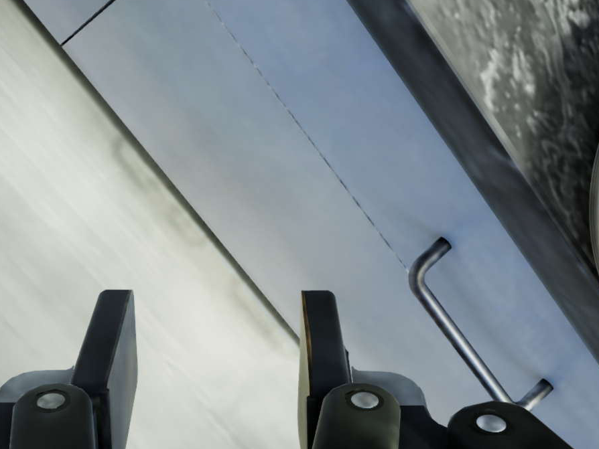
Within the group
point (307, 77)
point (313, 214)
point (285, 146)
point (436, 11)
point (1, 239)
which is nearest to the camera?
point (436, 11)

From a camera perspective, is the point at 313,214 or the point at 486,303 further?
the point at 313,214

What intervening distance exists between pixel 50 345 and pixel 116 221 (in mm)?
180

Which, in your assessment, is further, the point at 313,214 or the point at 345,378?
the point at 313,214

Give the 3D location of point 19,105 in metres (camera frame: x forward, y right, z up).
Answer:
(1.072, -0.342, 0.146)

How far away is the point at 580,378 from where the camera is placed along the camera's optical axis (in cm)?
43.5

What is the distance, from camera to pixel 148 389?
1167 millimetres

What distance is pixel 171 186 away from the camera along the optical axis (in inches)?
45.25

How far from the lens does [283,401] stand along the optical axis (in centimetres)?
123.7

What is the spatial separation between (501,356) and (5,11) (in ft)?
2.60

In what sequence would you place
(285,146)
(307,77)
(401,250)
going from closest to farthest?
(307,77)
(401,250)
(285,146)

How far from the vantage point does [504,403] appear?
13.6 centimetres

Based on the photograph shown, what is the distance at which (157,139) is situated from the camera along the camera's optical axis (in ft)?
3.03

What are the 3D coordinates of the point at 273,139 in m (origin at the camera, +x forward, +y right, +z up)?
(0.564, -0.016, 0.054)

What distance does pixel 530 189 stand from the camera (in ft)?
1.02

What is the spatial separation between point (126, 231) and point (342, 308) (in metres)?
0.45

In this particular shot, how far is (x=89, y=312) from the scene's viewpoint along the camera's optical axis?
1128mm

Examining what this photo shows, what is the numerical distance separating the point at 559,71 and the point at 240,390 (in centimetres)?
96.1

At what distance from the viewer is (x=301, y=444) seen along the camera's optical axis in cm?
16.2

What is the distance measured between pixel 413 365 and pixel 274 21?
1.216ft

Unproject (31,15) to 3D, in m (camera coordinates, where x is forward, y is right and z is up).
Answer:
(1.066, -0.326, 0.255)

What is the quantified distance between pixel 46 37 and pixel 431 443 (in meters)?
1.03

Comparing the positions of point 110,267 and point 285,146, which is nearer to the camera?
point 285,146
